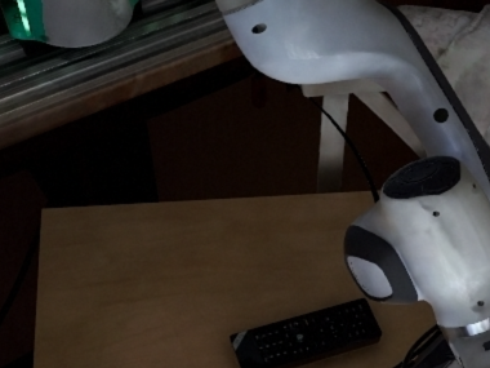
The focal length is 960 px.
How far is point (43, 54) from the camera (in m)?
1.286
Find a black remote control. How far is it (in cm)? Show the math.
Location: (261, 344)
Endpoints: (234, 359), (376, 319)
Size in the image = sqrt((376 - 234)^2 + (359 - 319)^2) = 148 px
True size: about 16.2 cm
Depth = focal length * true size / size in the image = 960 * 16.2 / 148 = 105.1 cm
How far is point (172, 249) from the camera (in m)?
1.124
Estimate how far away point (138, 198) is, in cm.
149.8
